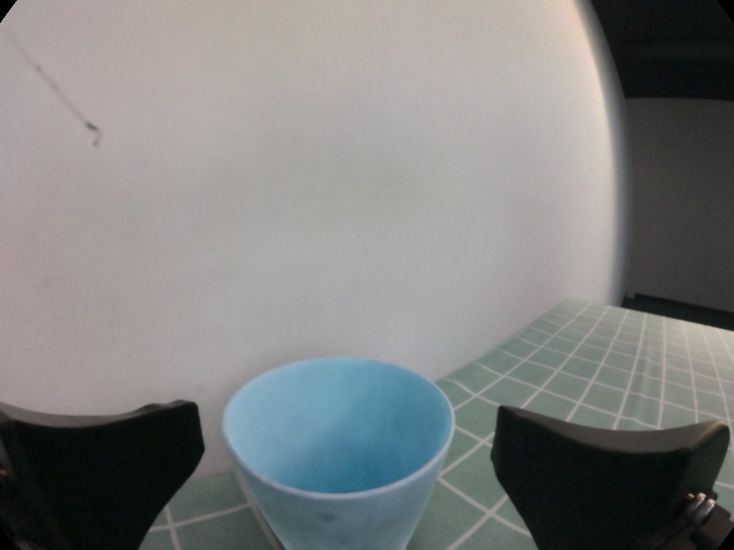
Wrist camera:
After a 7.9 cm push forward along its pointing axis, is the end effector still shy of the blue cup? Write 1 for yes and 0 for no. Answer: 0
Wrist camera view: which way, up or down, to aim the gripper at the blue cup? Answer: Down
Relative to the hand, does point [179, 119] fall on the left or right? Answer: Left
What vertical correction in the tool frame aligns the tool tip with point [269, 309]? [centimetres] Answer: 3.5 cm up
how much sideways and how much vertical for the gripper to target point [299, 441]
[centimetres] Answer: 2.2 cm to the left; 2.2 cm down
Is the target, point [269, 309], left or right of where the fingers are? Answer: Left
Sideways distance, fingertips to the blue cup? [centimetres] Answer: 0.4 cm to the right
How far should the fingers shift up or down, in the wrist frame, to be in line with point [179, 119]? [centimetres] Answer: 12.4 cm up
